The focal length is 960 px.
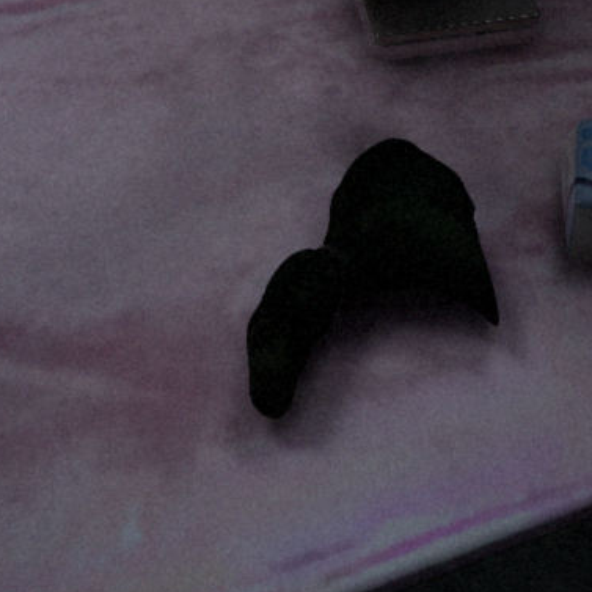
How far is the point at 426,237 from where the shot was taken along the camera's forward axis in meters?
0.43

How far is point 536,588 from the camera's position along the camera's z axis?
3.755 ft

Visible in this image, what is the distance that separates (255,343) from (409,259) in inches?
3.10

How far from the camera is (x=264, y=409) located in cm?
40.9

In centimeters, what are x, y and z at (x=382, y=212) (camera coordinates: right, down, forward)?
(3.9, -3.8, 43.8)

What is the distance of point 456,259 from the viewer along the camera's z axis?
1.406 feet

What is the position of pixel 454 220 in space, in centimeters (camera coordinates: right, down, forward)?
(7.0, -3.4, 43.3)

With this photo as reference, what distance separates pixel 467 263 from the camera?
0.43m

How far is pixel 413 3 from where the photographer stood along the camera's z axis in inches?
22.64

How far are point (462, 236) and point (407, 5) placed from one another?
0.21 metres

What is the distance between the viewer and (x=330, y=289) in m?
0.43

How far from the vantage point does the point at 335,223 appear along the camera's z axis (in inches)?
18.00

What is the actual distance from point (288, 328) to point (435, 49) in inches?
9.51
